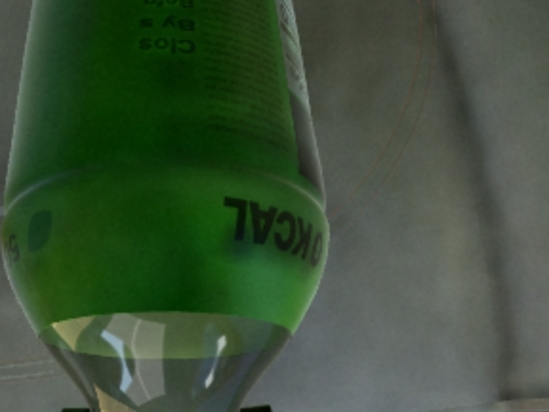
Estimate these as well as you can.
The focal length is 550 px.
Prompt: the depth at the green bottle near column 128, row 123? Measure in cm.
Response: 8.2

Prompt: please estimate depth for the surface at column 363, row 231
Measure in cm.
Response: 21.0

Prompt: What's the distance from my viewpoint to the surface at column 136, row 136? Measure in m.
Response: 0.081

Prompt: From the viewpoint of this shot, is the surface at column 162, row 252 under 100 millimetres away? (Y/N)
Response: Y

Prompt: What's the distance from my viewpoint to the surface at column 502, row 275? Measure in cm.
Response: 21.4

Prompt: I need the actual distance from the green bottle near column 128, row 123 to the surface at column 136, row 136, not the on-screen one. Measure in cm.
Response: 0.3

